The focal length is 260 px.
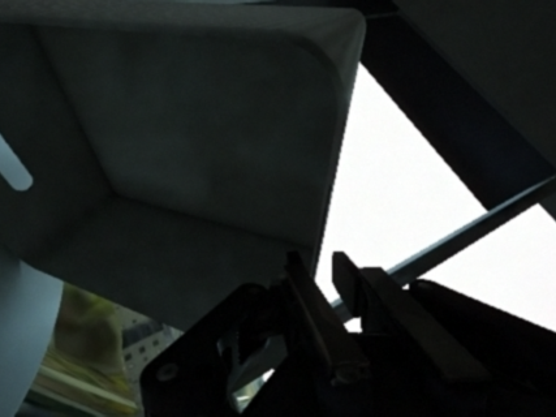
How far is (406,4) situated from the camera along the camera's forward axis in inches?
56.30

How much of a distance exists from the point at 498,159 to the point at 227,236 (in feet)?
5.457

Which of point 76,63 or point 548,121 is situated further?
point 548,121

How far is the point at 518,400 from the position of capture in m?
0.066

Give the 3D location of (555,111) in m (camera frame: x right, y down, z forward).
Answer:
(1.090, -0.383, 1.102)

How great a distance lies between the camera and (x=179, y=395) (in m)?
0.064

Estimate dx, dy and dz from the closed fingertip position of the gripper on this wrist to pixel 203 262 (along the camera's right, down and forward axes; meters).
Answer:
(-0.122, 0.036, 0.180)

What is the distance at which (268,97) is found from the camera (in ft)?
0.815

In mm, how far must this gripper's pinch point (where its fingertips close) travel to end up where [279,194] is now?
167

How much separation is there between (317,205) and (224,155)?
0.124m

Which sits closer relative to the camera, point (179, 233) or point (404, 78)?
point (179, 233)

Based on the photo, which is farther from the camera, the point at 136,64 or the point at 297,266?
the point at 136,64

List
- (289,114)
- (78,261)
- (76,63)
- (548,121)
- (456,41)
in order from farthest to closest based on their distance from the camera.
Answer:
(456,41) > (548,121) > (78,261) > (76,63) > (289,114)

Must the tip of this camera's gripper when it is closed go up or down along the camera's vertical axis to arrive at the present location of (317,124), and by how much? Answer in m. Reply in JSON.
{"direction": "up", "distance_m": 0.115}

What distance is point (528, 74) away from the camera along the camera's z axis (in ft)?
3.713

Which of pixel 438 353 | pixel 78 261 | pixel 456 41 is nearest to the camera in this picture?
pixel 438 353

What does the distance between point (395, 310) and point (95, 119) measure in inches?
16.12

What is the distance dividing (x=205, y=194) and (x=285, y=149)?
0.148m

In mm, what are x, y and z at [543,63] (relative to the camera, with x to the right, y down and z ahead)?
(1028, -565, 1083)

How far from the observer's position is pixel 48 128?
0.320m

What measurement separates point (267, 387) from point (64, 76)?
0.412 m

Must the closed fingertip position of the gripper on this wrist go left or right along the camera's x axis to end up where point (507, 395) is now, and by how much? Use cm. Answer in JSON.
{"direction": "right", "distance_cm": 3.4}

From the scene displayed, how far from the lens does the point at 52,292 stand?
378 mm

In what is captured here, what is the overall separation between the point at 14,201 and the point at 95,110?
0.149 metres

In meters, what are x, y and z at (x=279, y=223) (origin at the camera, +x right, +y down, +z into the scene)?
(0.000, 0.020, 0.355)

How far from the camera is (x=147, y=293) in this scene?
31.1 centimetres

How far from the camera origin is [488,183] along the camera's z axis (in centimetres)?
136.1
